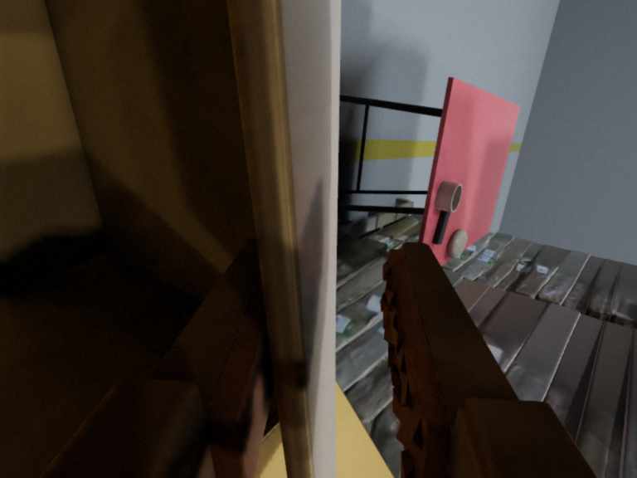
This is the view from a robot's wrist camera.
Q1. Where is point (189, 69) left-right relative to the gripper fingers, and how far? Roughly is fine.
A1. For point (189, 69): 3 in left.

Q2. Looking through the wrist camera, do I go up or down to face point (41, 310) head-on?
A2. The gripper should go down.

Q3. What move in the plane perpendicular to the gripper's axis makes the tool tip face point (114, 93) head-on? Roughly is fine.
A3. That's 6 in left and 0 in up.

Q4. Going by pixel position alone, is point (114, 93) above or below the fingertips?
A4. In the image, point (114, 93) is above the fingertips.

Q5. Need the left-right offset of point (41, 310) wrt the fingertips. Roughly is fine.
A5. Maybe 9 in left.

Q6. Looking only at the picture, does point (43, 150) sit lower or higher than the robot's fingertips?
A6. In the picture, point (43, 150) appears higher than the robot's fingertips.

